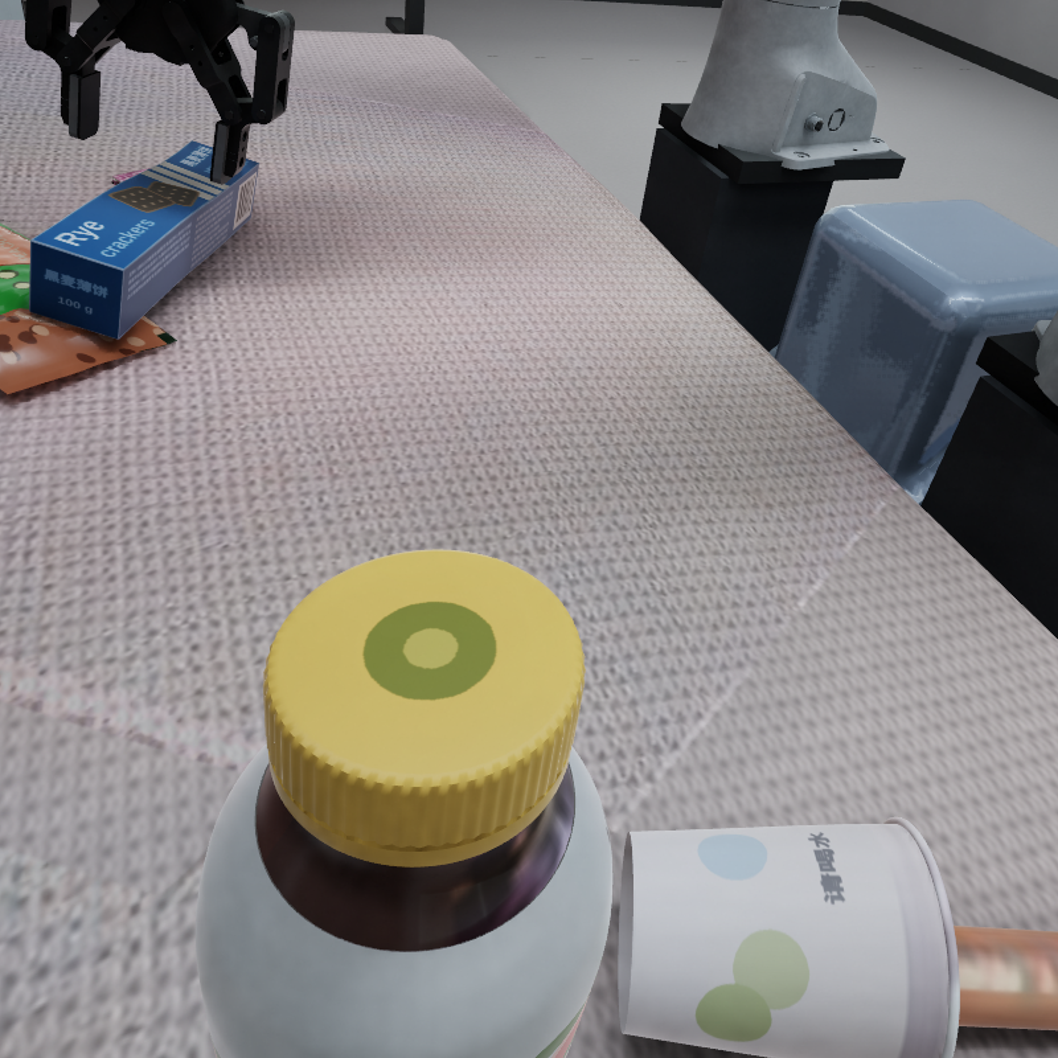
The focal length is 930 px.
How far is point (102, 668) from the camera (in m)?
0.36
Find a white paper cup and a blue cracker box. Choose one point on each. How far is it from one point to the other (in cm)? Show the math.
White paper cup: pixel (791, 944), depth: about 25.5 cm
Blue cracker box: pixel (183, 210), depth: about 57.2 cm
Offset in the image plane: about 40.3 cm
Depth offset = 57.2 - 25.5 = 31.7 cm
Distance = sqrt(offset in the image plane^2 + depth offset^2) = sqrt(40.3^2 + 31.7^2) = 51.3 cm
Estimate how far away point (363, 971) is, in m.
0.12
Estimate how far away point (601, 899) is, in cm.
14.1
